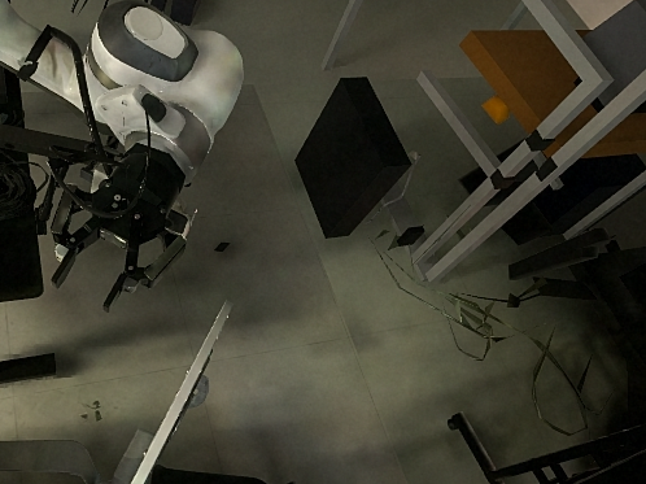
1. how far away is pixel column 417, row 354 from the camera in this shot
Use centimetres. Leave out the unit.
219
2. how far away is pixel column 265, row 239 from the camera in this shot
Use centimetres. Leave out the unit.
222
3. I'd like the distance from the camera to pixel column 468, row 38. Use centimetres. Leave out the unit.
213
